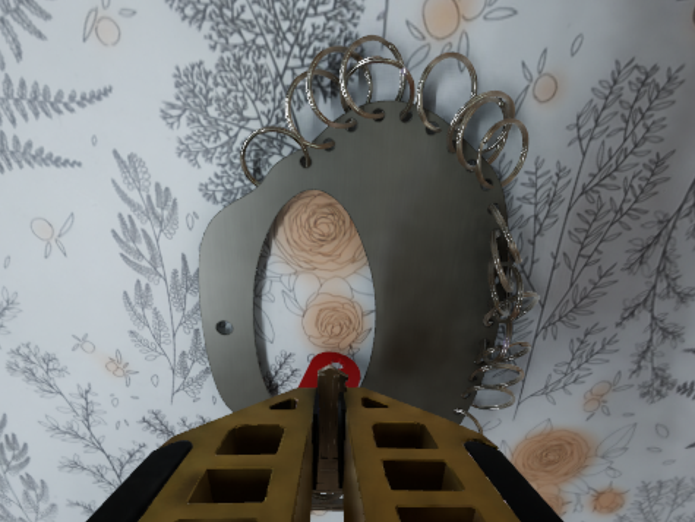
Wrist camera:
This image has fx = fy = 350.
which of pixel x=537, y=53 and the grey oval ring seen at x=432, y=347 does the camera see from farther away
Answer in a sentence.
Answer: The grey oval ring seen at x=432, y=347 is further away.
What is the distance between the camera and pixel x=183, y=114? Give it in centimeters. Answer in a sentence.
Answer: That's 11.5 centimeters.
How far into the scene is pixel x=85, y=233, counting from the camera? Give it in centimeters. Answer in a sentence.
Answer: Its depth is about 12.8 centimeters.
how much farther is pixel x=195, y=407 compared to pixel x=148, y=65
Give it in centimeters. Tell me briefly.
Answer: About 5.2 centimeters further away.
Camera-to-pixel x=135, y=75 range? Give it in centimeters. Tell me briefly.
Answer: Approximately 11.0 centimeters.
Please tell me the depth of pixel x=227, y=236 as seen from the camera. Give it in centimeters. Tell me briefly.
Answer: About 12.7 centimeters.
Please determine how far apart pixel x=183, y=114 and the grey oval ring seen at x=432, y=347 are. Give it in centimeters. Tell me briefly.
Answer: 12.8 centimeters
